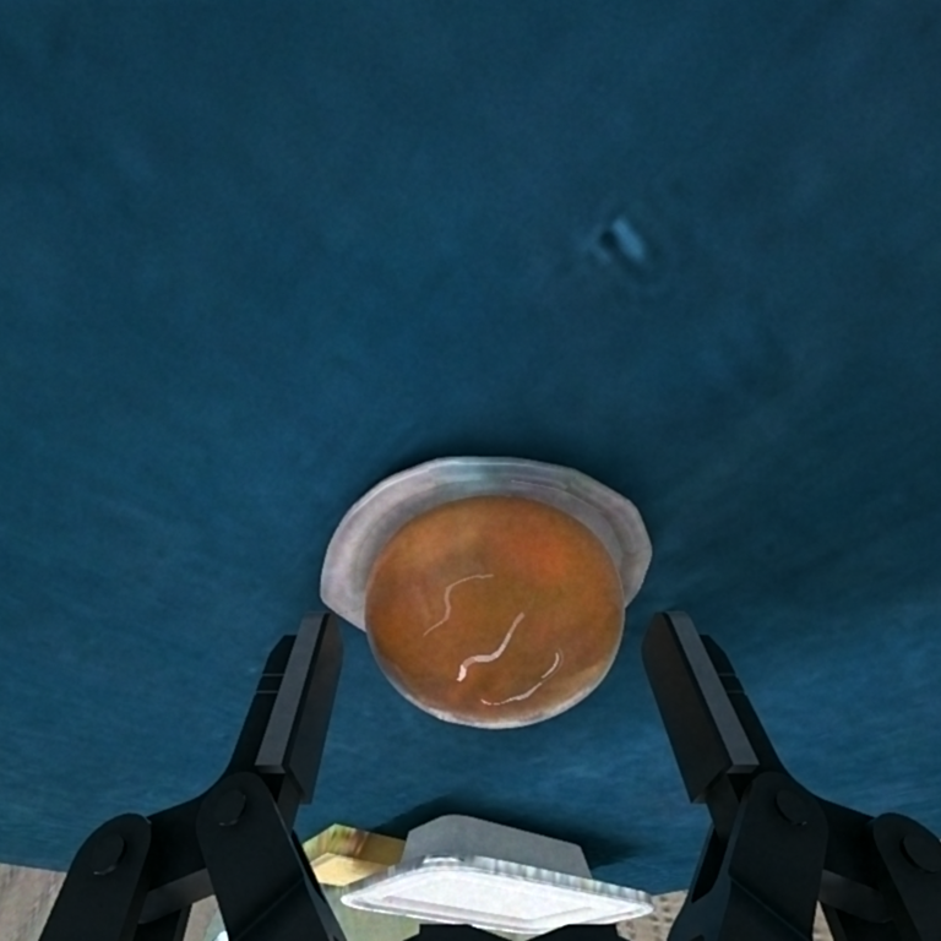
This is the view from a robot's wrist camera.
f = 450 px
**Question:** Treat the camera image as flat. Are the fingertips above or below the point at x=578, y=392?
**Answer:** In the camera image, the fingertips are below the point at x=578, y=392.

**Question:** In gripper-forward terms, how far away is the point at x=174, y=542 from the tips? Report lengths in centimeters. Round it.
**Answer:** About 2 centimeters.

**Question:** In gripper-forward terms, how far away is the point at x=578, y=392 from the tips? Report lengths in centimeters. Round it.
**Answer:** About 2 centimeters.

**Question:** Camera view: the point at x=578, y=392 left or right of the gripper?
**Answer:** Right, that's it.

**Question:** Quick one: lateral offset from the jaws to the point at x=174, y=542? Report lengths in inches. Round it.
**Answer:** 4 inches to the left to line up with the point at x=174, y=542.

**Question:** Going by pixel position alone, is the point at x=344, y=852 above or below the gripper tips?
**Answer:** The point at x=344, y=852 appears below the gripper tips in the frame.

